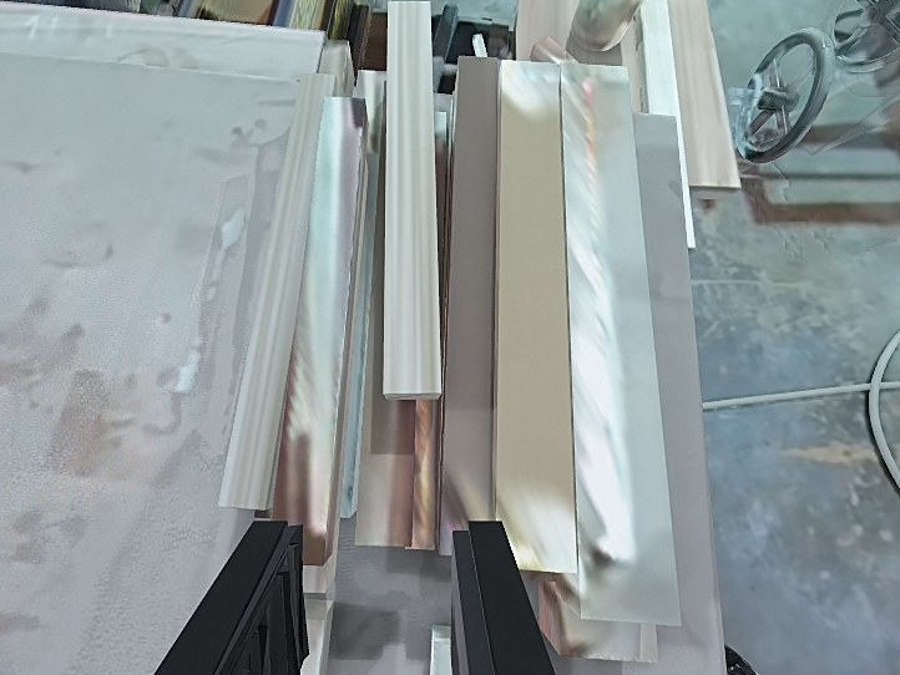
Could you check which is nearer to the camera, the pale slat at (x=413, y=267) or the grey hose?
The pale slat.
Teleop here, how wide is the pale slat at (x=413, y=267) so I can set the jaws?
About 0.022m.
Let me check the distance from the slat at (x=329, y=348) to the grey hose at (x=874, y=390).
About 1.477m.
